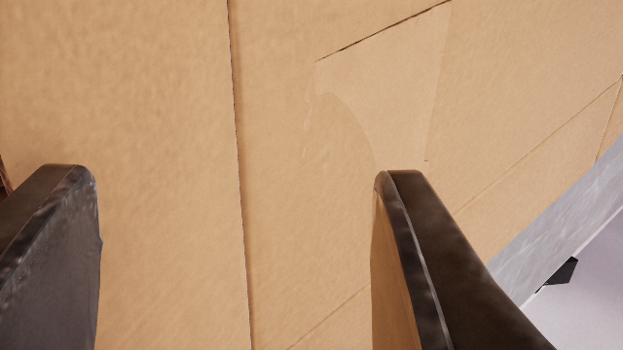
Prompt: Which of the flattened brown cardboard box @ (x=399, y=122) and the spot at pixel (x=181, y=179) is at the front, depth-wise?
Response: the spot at pixel (x=181, y=179)

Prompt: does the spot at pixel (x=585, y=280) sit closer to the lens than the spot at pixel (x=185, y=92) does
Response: no

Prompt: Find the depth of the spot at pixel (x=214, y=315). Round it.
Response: ~18 cm

